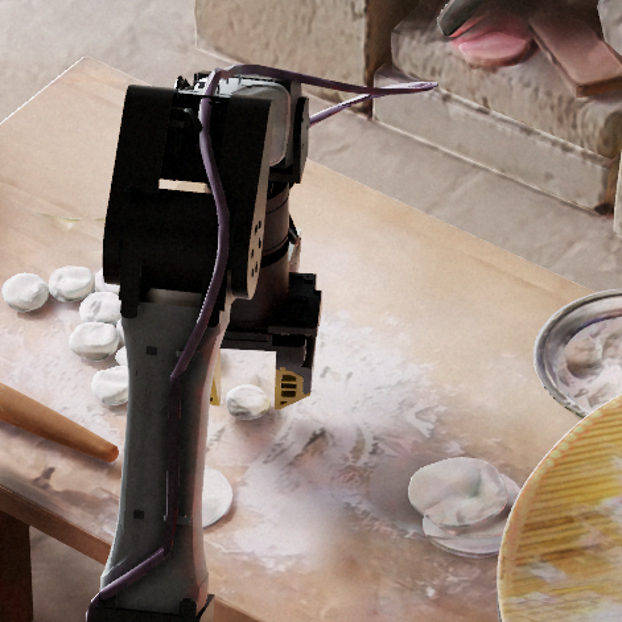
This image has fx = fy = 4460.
estimated depth of the point at (169,531): 2.7 meters.
estimated depth of the point at (119,390): 3.1 meters.
estimated depth of the point at (293,377): 3.1 meters.
estimated depth of the point at (200,593): 2.8 meters.
estimated depth of the point at (515,538): 2.7 meters.
estimated depth of the point at (13,388): 3.1 meters.
